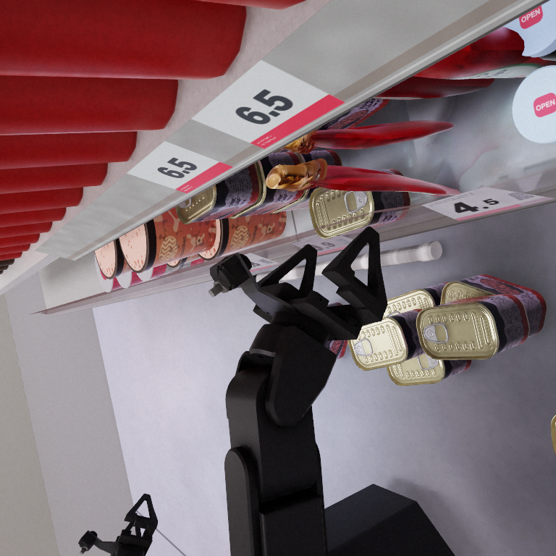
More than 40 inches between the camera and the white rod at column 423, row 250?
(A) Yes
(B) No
(B)
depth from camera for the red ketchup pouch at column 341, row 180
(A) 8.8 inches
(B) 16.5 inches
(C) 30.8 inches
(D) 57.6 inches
(B)
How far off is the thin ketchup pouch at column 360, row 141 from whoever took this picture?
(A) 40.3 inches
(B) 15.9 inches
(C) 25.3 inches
(B)
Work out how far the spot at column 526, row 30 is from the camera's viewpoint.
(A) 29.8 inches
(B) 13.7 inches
(B)
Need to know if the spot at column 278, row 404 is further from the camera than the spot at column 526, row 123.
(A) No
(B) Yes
(B)
